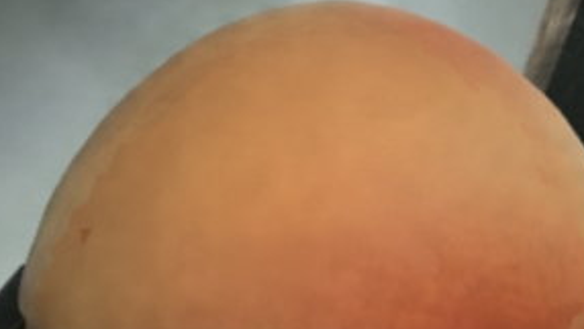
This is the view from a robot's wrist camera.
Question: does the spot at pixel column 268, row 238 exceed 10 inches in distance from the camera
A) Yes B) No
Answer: B)

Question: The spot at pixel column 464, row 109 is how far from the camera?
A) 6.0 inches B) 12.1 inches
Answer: A)

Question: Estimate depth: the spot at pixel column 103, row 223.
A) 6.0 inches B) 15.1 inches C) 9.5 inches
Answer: A)

